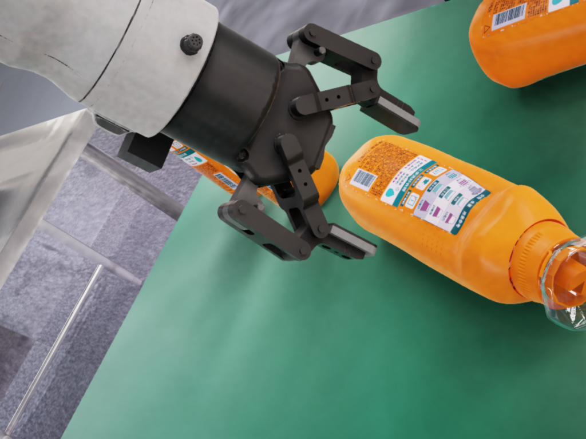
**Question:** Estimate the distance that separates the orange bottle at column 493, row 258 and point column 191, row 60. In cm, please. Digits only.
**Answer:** 24.9

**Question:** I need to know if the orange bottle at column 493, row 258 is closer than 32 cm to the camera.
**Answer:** Nope.

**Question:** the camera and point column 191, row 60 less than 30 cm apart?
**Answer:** Nope.

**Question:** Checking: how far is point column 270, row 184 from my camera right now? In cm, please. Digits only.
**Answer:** 54.4

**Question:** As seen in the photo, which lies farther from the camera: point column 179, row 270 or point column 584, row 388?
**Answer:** point column 179, row 270

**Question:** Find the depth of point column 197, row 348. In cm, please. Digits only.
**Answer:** 96.6

